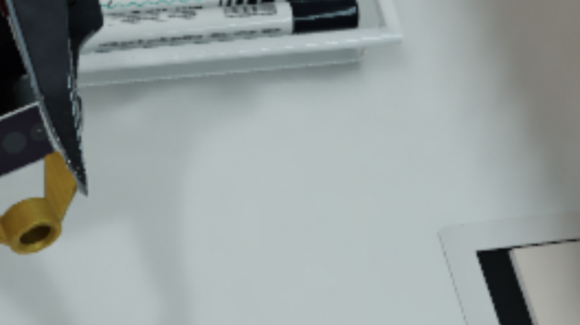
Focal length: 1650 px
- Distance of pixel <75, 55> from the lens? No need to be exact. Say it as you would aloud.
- Fifty-two centimetres
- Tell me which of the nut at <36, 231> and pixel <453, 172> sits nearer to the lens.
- The nut at <36, 231>
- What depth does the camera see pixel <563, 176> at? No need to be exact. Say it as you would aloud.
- Seventy-two centimetres
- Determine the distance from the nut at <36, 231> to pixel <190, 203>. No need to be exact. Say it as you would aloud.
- Twenty-two centimetres
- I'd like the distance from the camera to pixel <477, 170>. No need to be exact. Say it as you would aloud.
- Seventy-two centimetres
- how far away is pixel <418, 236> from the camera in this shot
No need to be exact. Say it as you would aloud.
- Sixty-nine centimetres
